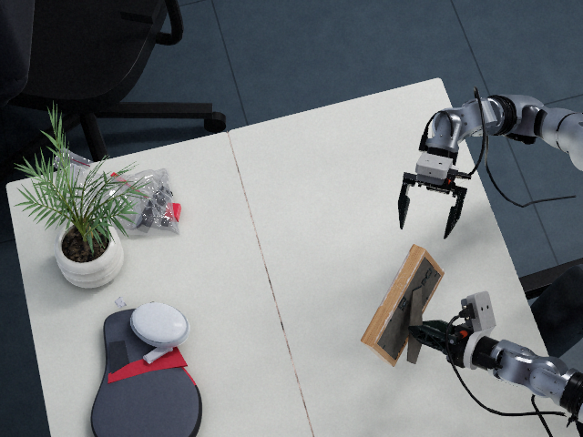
1. Estimate the distance that separates the green plant at (x=93, y=247) and the surface at (x=399, y=239). (Unit: meters) Answer in JSON.
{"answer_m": 0.53}
2. Straight-line distance, the surface at (x=105, y=371) to the surface at (x=293, y=371)? (Unit: meters) Answer in JSON.
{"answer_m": 0.31}
3. I'd like to know the distance between the surface at (x=363, y=330) and the surface at (x=561, y=362). (Unit: meters) Answer in JSON.
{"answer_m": 0.41}
4. what depth is the surface at (x=324, y=378) at
(Unit: meters) Answer in JSON.
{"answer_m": 2.52}
5. What's the camera's distance to the surface at (x=561, y=362)? (Unit: meters) Answer in JSON.
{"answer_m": 2.27}
6. Distance of the surface at (x=293, y=371) from camera < 4.7 meters? Answer in JSON.
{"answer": true}
